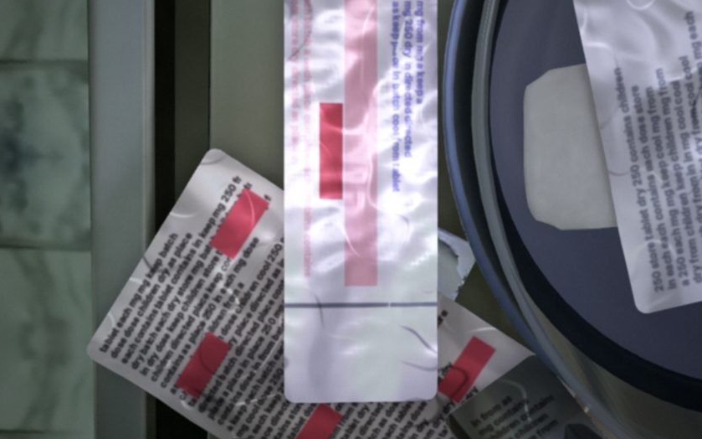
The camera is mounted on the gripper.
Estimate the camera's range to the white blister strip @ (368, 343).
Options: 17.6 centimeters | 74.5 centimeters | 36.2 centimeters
17.6 centimeters
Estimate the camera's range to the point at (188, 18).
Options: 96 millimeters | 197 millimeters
197 millimeters
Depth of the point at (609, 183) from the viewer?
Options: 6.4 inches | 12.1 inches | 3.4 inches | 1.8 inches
6.4 inches
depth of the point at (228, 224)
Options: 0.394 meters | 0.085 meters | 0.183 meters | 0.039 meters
0.183 meters
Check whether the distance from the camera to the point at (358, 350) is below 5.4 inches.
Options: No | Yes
No
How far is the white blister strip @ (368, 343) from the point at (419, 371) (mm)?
16 millimeters
